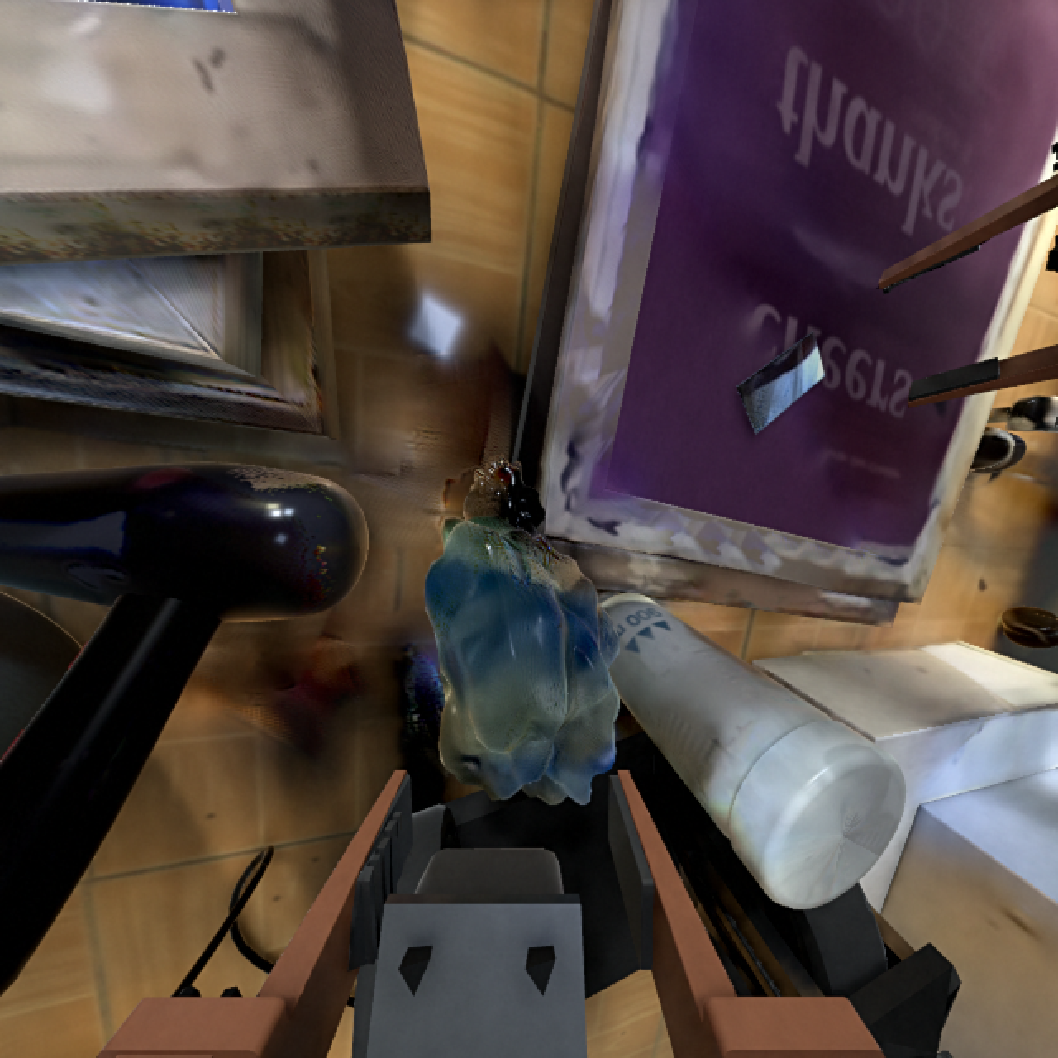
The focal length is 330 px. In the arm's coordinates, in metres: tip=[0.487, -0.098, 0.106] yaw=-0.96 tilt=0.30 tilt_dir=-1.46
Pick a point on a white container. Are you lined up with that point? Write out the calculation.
White container: pixel (663, 676)
Spot straight below the gripper: (500, 752)
Error right in the picture ≈ 0.122 m
Error up in the picture ≈ -0.019 m, ignoring height (the point only appears above the landing spot because of the viewpoint)
Picture right, in the arm's axes = (cos(yaw), sin(yaw)) = (cos(-0.96), sin(-0.96)) = (0.574, -0.819)
Picture up, in the arm's axes = (-sin(yaw), cos(yaw)) = (0.819, 0.574)
Move = error right × picture right + error up × picture up = 0.122 × (0.574, -0.819) + (-0.019) × (0.819, 0.574) = (0.054, -0.111) m
Target = tip + move = (0.487, -0.098) + (0.054, -0.111) = (0.541, -0.209) m
Length of the move = √(0.054² + (-0.111)²) = 0.123 m
Lined up (within 0.02 m)? 0.123 ≥ 0.02, so no
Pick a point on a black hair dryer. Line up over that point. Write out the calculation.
Black hair dryer: pixel (101, 538)
Spot straight below the gripper: (500, 752)
Error right in the picture ≈ -0.173 m
Error up in the picture ≈ 0.089 m
Picture right, in the arm's axes = (cos(yaw), sin(yaw)) = (cos(-0.96), sin(-0.96)) = (0.574, -0.819)
Picture up, in the arm's axes = (-sin(yaw), cos(yaw)) = (0.819, 0.574)
Move = error right × picture right + error up × picture up = -0.173 × (0.574, -0.819) + 0.089 × (0.819, 0.574) = (-0.026, 0.193) m
Target = tip + move = (0.487, -0.098) + (-0.026, 0.193) = (0.461, 0.095) m
Length of the move = √((-0.026)² + 0.193²) = 0.195 m
Lined up before the move (within 0.02 m)? 0.195 ≥ 0.02, so no
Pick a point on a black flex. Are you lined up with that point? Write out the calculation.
Black flex: pixel (245, 948)
Spot straight below the gripper: (500, 752)
Error right in the picture ≈ -0.209 m
Error up in the picture ≈ -0.306 m
Picture right, in the arm's axes = (cos(yaw), sin(yaw)) = (cos(-0.96), sin(-0.96)) = (0.574, -0.819)
Picture up, in the arm's axes = (-sin(yaw), cos(yaw)) = (0.819, 0.574)
Move = error right × picture right + error up × picture up = -0.209 × (0.574, -0.819) + (-0.306) × (0.819, 0.574) = (-0.371, -0.004) m
Target = tip + move = (0.487, -0.098) + (-0.371, -0.004) = (0.116, -0.102) m
Length of the move = √((-0.371)² + (-0.004)²) = 0.371 m
Lined up (within 0.02 m)? 0.371 ≥ 0.02, so no
